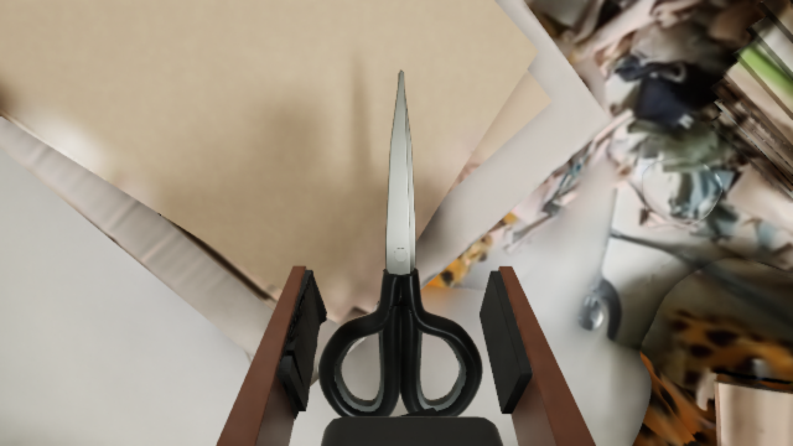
1. What is the distance that the fingertips are from the cardboard sheet at pixel <534, 96>? (Unit: cm) Just the number.
12.2
2. How far is the surface at <217, 131> displaced sideways from the gripper fingers? (Unit: cm) Just the number. Count left as positive.
8.9
3. Are your fingers closer to the surface at <338, 185> or the surface at <9, 146>?
surface at <338, 185>
4. How far ahead of your fingertips is the surface at <217, 131>, counting only the way the gripper faces? (Unit: cm) Just the number.
7.7
